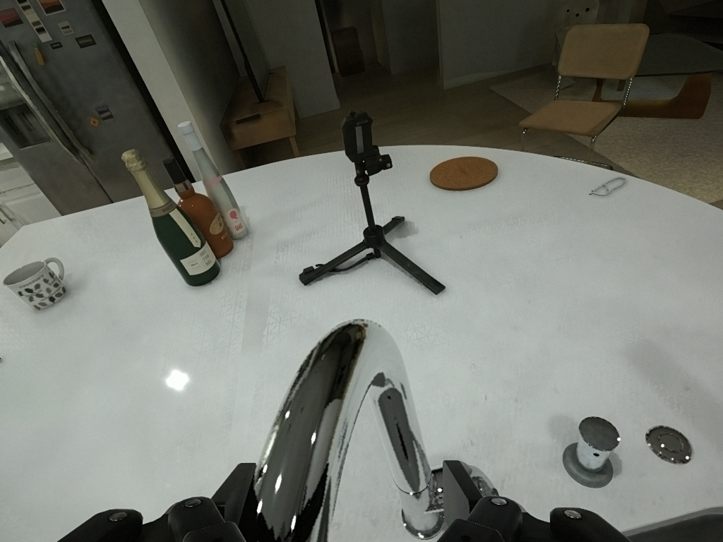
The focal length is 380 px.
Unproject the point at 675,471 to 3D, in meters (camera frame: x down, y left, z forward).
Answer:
(0.229, -0.358, 0.438)

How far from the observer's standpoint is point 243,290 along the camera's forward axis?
86.0 centimetres

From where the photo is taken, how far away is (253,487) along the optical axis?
0.420 ft

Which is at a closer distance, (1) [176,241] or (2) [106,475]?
(2) [106,475]

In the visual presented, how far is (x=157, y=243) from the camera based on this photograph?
1.112 m

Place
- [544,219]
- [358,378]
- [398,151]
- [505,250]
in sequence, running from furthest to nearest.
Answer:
[398,151] > [544,219] > [505,250] > [358,378]

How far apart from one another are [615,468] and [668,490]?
51 mm

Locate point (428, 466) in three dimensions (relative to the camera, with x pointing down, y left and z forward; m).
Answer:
(0.186, -0.063, 0.365)

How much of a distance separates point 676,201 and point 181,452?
1038mm

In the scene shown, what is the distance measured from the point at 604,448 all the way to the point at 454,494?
0.360m

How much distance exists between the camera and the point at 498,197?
0.939 m

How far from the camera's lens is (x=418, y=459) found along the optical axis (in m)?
0.335

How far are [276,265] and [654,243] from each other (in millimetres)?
775

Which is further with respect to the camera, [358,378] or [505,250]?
[505,250]

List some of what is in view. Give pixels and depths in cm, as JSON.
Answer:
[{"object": "chrome soap dispenser stem", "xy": [602, 441], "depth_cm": 40.2}, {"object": "white mug", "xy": [39, 282], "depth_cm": 93.6}, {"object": "dark wine bottle", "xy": [175, 228], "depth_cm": 81.6}, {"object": "round trivet", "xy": [465, 179], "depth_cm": 101.6}, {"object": "frosted bottle", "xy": [235, 225], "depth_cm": 100.7}, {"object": "black tripod", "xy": [353, 147], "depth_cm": 67.9}]

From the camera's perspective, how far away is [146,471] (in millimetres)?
571

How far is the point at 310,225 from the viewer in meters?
1.018

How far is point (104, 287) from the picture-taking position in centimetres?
98.8
